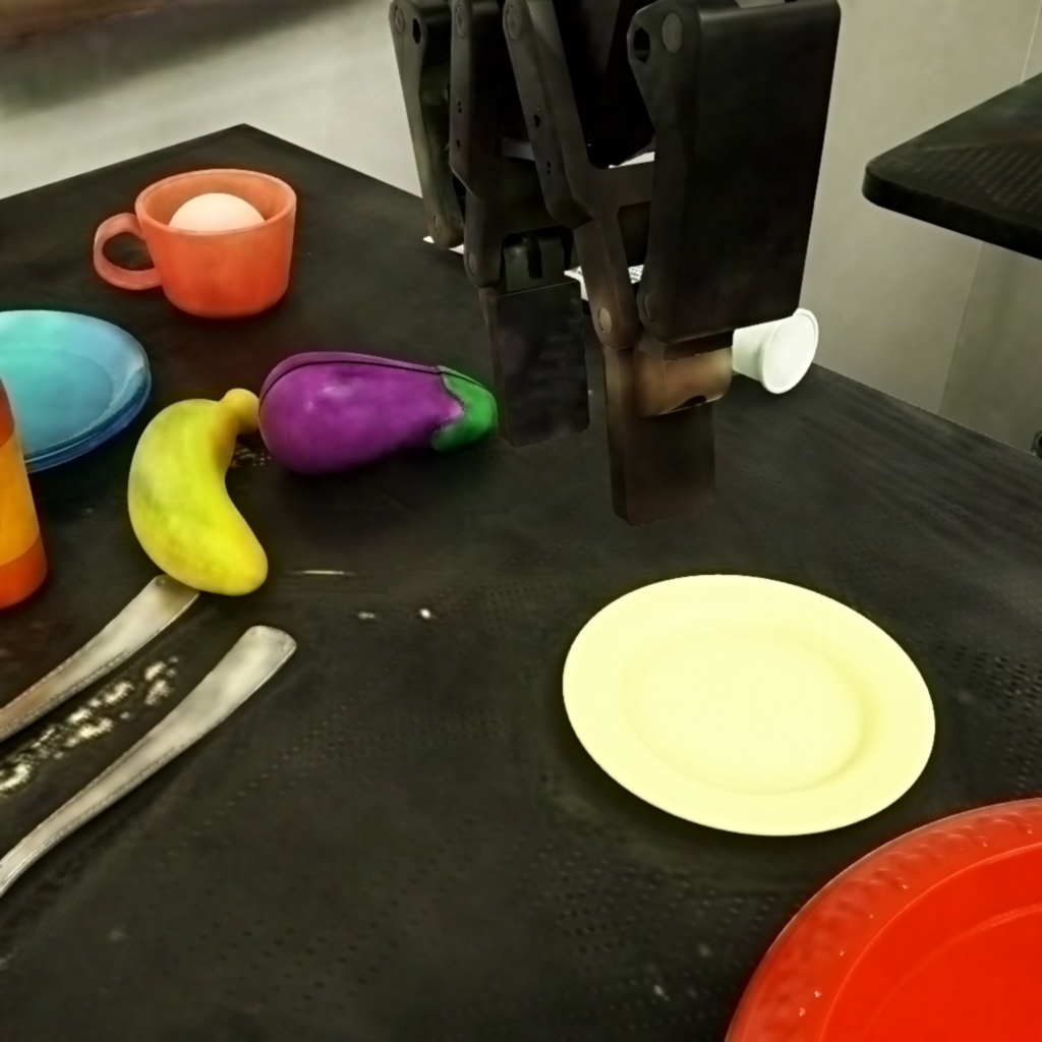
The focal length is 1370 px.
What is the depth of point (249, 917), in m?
0.304
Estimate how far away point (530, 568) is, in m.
0.406
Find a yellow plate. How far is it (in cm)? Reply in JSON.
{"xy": [741, 701], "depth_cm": 36.0}
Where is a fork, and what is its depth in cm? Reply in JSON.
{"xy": [250, 676], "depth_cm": 36.5}
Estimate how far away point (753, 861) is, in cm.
32.0
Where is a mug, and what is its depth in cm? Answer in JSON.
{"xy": [251, 285], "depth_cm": 50.9}
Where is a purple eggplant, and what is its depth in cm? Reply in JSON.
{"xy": [412, 404], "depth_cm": 43.0}
